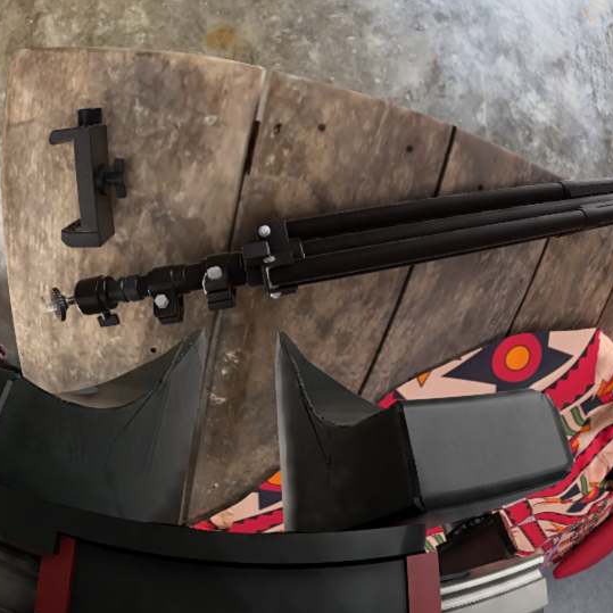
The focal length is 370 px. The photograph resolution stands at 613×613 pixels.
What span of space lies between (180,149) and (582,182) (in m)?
0.35

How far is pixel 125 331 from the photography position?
29.2 cm

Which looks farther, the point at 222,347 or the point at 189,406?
the point at 222,347

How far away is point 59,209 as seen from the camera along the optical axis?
23.1 cm

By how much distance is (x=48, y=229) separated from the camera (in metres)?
0.24

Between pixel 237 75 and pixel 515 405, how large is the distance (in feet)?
0.82

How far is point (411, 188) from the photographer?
0.27 m

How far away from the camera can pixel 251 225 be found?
265mm

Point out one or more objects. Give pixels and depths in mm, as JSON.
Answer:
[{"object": "black tripod", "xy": [279, 267], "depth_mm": 229}, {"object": "black phone clamp", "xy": [96, 233], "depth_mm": 217}]

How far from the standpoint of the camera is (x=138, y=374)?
0.08 metres

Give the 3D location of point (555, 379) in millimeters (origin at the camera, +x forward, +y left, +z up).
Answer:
(365, -294, -90)

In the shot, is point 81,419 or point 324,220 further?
point 324,220

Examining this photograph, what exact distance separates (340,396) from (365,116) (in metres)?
0.22

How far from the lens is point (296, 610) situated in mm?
21

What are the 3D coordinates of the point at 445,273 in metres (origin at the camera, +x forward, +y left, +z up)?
(0.304, -0.120, 0.026)

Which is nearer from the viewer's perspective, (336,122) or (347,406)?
(347,406)

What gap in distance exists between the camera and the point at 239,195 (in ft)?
0.83

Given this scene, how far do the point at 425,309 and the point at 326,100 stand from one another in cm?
19.3
